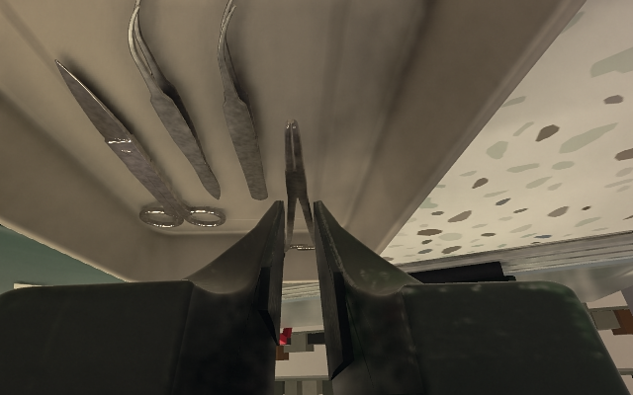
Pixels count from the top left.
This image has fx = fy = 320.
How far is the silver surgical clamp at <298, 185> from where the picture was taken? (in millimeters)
111 mm.

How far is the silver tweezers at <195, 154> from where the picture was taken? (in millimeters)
142 mm.

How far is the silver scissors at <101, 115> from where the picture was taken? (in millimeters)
119 mm.

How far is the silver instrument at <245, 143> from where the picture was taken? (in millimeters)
136 mm.

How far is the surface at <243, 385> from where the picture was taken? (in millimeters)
58 mm.

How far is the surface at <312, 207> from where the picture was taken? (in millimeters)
210 mm.

